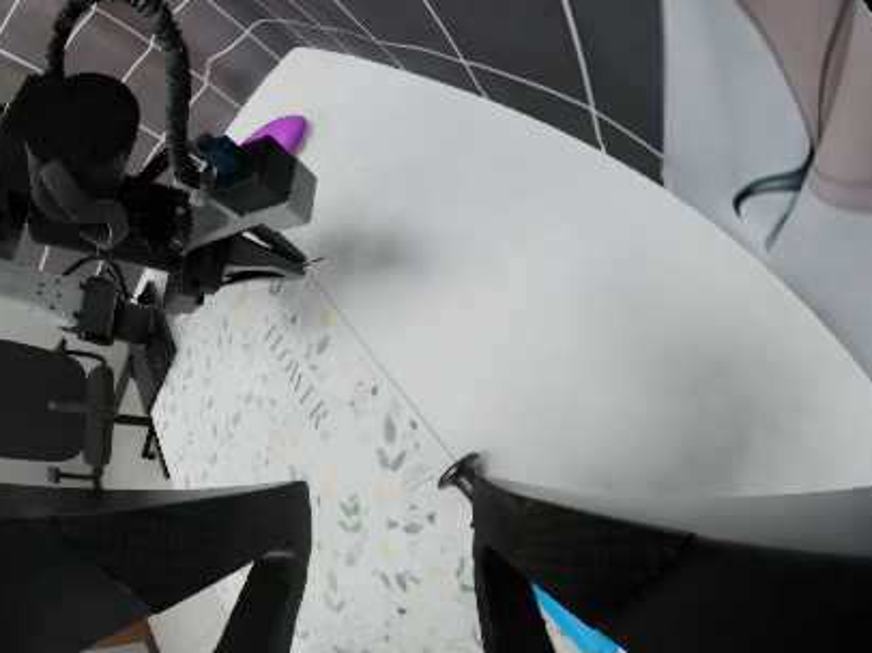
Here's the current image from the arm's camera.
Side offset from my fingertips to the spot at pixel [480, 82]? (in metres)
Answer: right: 0.066 metres
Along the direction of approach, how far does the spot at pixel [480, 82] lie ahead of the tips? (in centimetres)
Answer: 24.5 centimetres
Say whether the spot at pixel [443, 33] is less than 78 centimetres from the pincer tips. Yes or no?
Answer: yes
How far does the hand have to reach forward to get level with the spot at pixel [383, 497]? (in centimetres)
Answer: 19.9 centimetres
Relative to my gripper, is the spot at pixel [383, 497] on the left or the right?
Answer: left
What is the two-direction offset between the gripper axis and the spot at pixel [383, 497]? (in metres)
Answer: left: 0.014 metres, down: 0.105 metres
